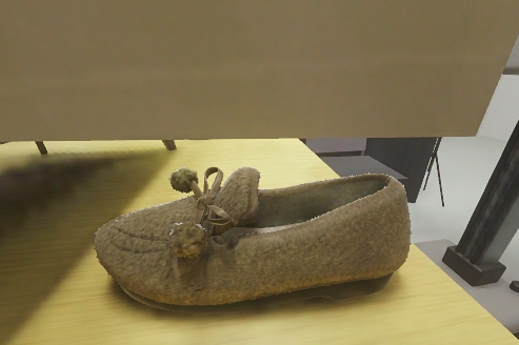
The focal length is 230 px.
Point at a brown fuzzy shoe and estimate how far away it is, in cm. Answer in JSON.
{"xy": [307, 248], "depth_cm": 14.7}
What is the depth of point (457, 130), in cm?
9.1
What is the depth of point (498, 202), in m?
0.787
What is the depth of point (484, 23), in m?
0.074
